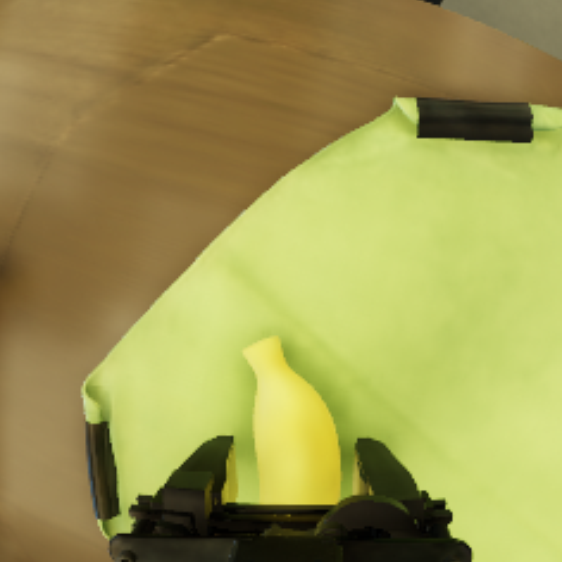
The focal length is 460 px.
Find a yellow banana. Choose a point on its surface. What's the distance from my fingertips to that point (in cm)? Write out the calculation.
Where the fingertips would meet: pixel (295, 465), depth ≈ 16.8 cm
Yellow banana: pixel (282, 417), depth ≈ 15.4 cm
Forward = object depth - fingertip depth = 15.4 - 16.8 = -1.4 cm
Right of the fingertips ≈ -0.4 cm
Down from the fingertips ≈ -2.6 cm
Total distance = √(forward² + right² + down²) = √((-1.4)² + (-0.4)² + (-2.6)²) = 3.0 cm
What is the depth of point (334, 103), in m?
0.177
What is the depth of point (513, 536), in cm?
18.0
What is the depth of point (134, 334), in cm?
17.8
